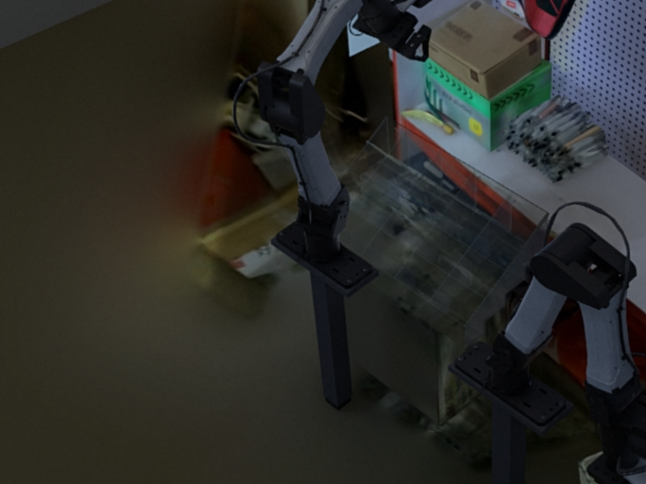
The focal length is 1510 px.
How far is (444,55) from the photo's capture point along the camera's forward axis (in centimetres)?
294.5

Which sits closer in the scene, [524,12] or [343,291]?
[343,291]

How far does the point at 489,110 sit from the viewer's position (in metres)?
2.927

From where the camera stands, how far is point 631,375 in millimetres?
2302

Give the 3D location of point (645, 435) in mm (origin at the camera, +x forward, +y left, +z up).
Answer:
(2310, -492, -296)

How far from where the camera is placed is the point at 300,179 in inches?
104.10

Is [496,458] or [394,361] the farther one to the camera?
[394,361]

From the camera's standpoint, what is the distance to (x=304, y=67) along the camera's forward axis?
2.444 m

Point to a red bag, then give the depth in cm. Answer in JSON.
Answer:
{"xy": [546, 2], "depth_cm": 286.1}

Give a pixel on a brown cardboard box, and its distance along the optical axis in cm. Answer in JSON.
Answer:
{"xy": [497, 58], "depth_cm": 289.2}

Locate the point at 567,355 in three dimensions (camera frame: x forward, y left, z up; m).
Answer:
(3.006, -0.486, -0.225)

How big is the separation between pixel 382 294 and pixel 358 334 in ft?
0.614

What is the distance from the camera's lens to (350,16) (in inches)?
98.93

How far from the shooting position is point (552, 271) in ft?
7.206

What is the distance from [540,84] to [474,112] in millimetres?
144

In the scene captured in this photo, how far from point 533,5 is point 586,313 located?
34.69 inches

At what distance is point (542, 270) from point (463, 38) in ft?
2.824

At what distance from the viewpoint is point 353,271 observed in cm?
274.6

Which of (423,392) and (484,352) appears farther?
(423,392)
